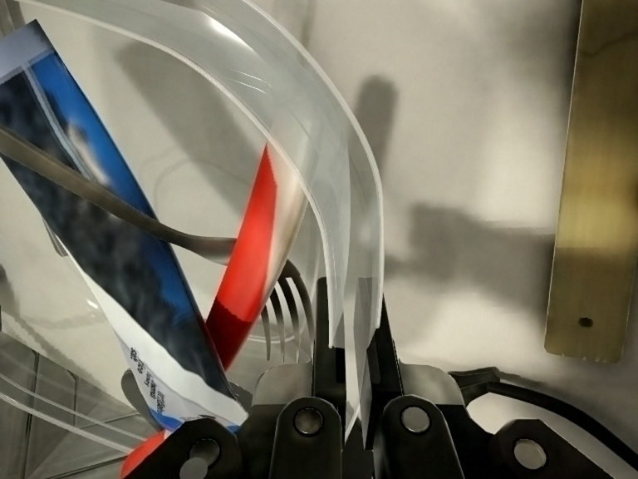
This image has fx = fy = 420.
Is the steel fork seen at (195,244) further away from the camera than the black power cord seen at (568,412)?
Nope.

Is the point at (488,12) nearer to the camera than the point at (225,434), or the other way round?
point at (225,434)

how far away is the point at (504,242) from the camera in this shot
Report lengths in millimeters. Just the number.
153

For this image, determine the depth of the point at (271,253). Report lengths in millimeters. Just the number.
119

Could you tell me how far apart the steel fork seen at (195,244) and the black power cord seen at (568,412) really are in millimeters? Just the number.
163

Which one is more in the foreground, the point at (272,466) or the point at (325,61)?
point at (272,466)

